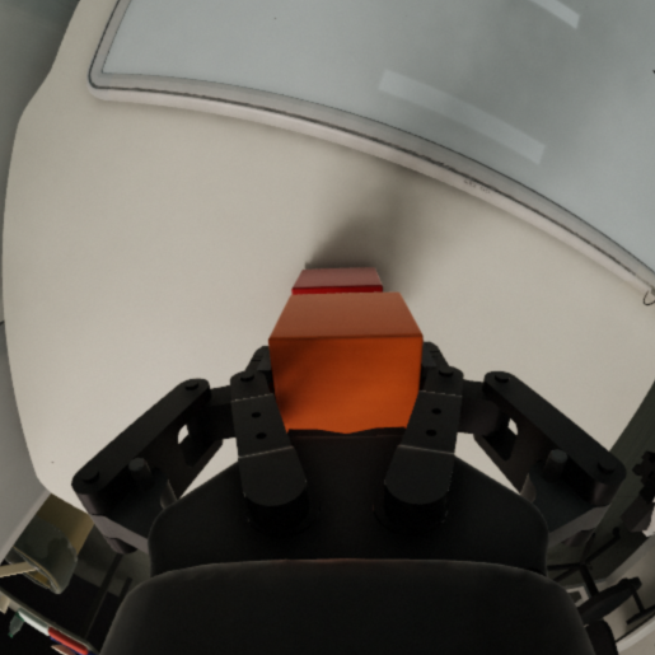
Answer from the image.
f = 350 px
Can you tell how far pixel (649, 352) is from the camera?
24.5 centimetres
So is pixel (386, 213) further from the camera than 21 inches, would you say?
nope
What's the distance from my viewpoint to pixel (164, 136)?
20.4 centimetres
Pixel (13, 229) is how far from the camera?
22.9 centimetres
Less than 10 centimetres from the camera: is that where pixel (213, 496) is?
yep
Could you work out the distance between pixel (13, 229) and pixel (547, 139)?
45.0 centimetres
